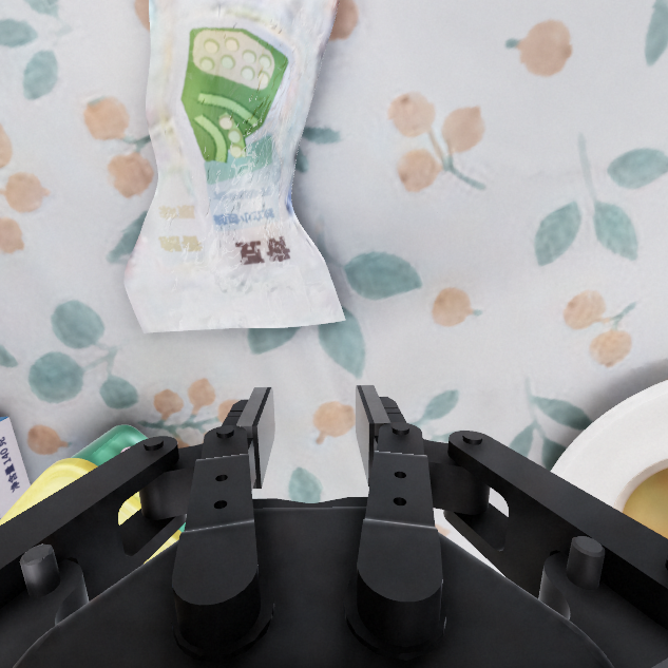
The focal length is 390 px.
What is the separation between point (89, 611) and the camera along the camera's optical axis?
57 millimetres

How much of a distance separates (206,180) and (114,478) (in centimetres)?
15.2

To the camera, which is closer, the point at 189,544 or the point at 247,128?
the point at 189,544

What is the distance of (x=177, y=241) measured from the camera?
20.8cm

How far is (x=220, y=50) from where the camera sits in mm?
179

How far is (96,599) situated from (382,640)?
4.5 centimetres

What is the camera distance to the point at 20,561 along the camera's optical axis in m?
0.07

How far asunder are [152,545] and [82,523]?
25mm

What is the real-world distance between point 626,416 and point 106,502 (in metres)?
0.28

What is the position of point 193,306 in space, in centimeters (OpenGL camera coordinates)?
(-7.9, 1.5, -21.8)

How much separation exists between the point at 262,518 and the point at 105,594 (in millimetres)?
29

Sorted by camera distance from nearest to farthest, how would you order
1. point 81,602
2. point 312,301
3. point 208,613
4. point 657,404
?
point 208,613 → point 81,602 → point 312,301 → point 657,404

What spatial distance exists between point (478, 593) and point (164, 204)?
0.21 meters

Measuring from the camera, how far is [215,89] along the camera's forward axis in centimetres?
18.0

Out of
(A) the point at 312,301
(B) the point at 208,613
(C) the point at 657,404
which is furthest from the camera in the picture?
(C) the point at 657,404

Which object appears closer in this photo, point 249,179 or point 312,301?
point 249,179

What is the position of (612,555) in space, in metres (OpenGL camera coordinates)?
(0.048, -0.038, -0.069)

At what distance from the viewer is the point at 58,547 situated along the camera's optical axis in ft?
0.24

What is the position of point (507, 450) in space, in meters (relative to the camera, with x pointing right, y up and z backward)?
(0.044, -0.030, -0.102)

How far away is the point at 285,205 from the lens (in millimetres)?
206

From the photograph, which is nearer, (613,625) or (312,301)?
(613,625)

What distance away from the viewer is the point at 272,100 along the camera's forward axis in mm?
182

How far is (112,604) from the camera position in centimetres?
5.8
